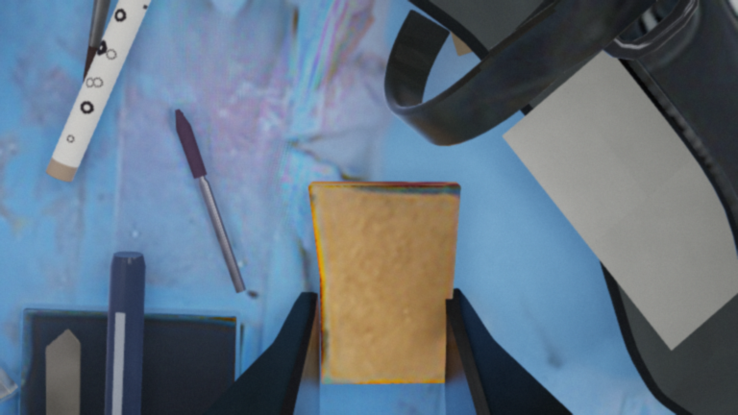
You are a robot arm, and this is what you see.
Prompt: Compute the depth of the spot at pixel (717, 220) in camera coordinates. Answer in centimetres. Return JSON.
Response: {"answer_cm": 19.0}

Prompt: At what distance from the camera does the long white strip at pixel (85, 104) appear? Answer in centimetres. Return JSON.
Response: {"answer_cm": 18.9}

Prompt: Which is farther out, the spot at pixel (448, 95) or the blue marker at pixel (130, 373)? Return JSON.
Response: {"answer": "blue marker at pixel (130, 373)"}

